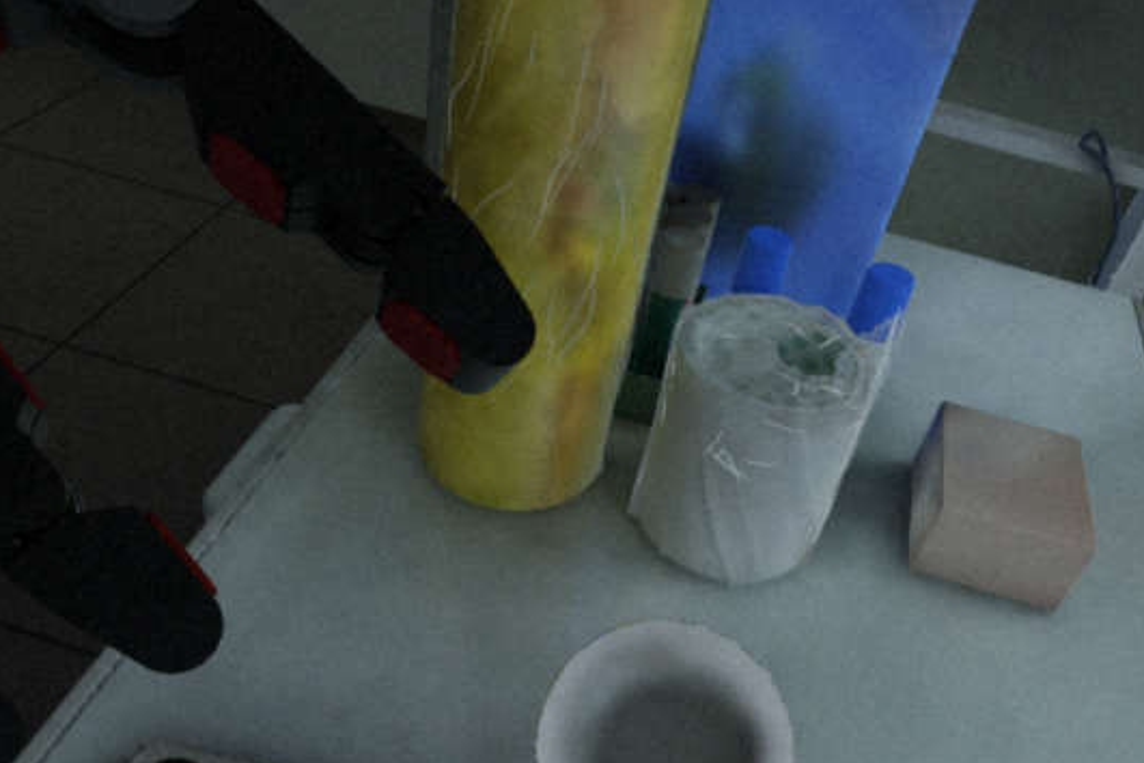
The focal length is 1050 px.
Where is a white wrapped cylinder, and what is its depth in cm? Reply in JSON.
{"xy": [789, 423], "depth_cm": 44.0}
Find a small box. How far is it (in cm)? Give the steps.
Pixel: (977, 509)
Edges: (911, 480), (1094, 532)
Span in pixels = sqrt((1094 - 911)^2 + (532 - 480)^2) = 190 px
Actual span: about 9.9 cm
Depth = focal length * actual span / span in pixels = 1050 * 9.9 / 190 = 54.7 cm
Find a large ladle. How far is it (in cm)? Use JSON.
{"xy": [692, 705], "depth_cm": 40.7}
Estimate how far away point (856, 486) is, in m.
0.582
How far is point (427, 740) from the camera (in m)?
0.421
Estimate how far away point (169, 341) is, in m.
2.042
